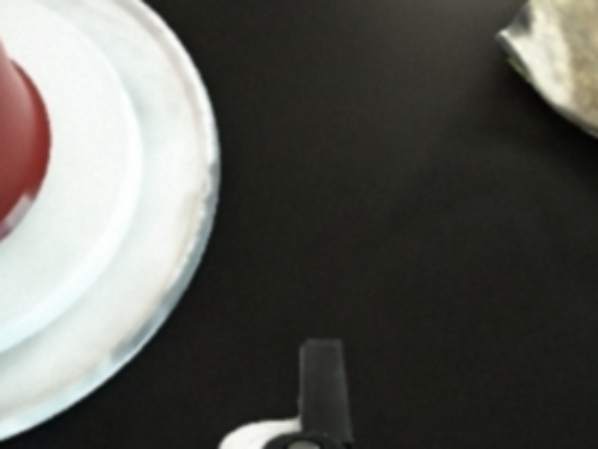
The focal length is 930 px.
Up or down in image to aim the fingers at the spot at (361,441): Down
the spot at (361,441) forward separation from the fingertips along the gripper's pointing direction: 9.0 cm
the spot at (264,381) left-right relation to gripper: Left
measured fingertip distance to the spot at (26,368): 16.0 cm
lateral move to align with the spot at (361,441): Left 1.5 cm
